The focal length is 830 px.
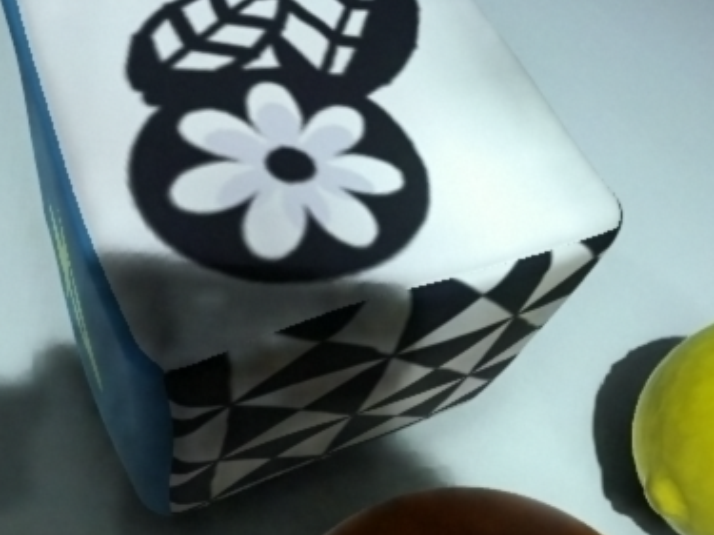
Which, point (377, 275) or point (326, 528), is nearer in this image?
point (377, 275)

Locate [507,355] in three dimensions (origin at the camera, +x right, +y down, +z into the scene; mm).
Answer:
(30, 17, 162)

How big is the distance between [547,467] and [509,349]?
48 mm

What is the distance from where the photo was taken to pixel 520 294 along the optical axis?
131 mm

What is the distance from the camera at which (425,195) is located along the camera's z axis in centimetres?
12.2

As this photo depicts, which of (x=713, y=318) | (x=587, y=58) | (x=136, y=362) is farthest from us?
(x=587, y=58)

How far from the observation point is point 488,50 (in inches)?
5.61

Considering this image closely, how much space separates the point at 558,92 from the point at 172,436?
0.188 metres

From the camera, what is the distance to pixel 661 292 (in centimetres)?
23.0

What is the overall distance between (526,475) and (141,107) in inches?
4.84

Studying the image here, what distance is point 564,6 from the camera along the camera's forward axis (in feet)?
0.957

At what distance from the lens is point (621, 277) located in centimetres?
23.0

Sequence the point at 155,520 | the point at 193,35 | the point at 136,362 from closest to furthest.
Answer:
the point at 136,362
the point at 193,35
the point at 155,520

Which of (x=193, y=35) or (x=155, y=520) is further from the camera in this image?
(x=155, y=520)

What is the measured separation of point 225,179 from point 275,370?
0.027 meters

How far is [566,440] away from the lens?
19.8 cm

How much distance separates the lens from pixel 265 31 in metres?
0.131

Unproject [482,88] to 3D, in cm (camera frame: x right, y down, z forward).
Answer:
(2.1, -3.0, 13.7)

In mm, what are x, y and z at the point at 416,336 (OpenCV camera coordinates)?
(9, 10, 126)

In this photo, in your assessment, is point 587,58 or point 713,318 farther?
point 587,58

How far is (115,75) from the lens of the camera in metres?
0.120

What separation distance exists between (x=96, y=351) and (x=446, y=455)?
0.087 meters

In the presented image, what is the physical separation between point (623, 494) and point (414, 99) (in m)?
0.115
